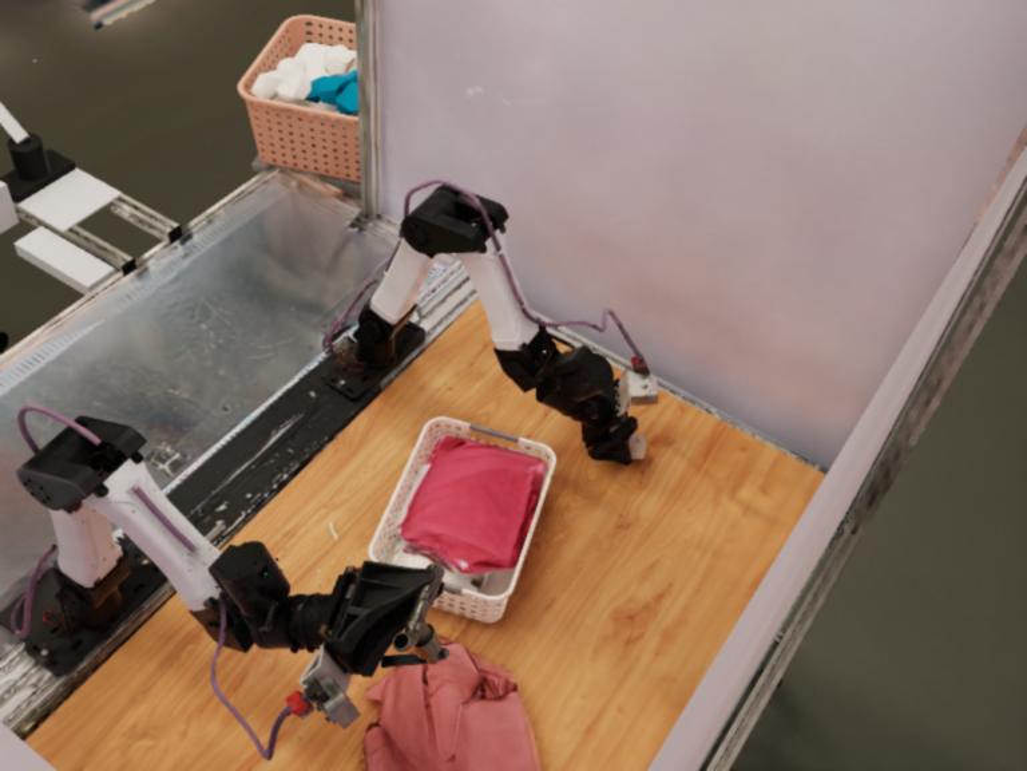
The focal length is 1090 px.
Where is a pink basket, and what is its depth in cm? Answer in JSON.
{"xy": [258, 105], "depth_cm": 207.6}
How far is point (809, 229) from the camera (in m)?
1.587
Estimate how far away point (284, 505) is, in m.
1.658
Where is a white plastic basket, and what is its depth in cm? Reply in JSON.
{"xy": [492, 611], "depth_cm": 156.3}
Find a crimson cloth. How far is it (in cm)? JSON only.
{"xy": [494, 489], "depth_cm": 159.2}
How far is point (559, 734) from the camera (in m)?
1.450
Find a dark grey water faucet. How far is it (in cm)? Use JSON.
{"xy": [423, 635], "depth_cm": 111.9}
